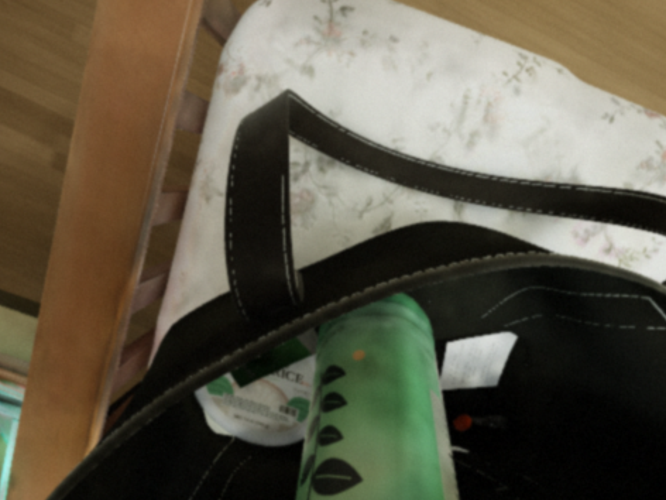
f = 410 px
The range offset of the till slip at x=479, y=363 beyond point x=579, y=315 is fourteen centimetres.
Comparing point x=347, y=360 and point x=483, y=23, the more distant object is point x=483, y=23.
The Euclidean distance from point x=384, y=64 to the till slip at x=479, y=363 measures thirty-two centimetres.
